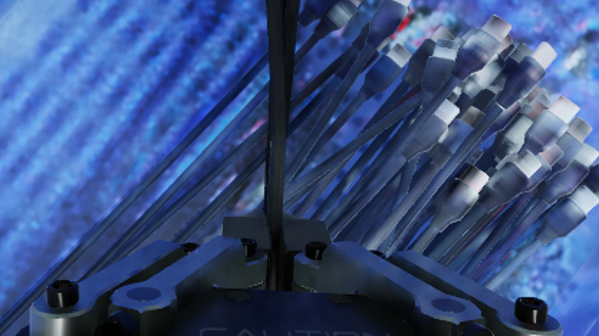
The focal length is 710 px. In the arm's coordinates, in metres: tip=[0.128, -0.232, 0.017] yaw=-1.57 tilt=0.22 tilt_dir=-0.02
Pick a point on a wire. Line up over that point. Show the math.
Wire: pixel (453, 203)
Spot straight below the gripper: (262, 209)
Error right in the image ≈ 0.069 m
Error up in the image ≈ 0.006 m
Image right, in the arm's axes = (cos(yaw), sin(yaw)) = (cos(-1.57), sin(-1.57)) = (0.001, -1.000)
Image up, in the arm's axes = (-sin(yaw), cos(yaw)) = (1.000, 0.001)
Move = error right × image right + error up × image up = 0.069 × (0.001, -1.000) + 0.006 × (1.000, 0.001) = (0.006, -0.069) m
New position = tip + move = (0.128, -0.232) + (0.006, -0.069) = (0.134, -0.301) m
Length of the move = √(0.006² + (-0.069)²) = 0.069 m
Lined up before moving (within 0.02 m)? 0.069 ≥ 0.02, so no
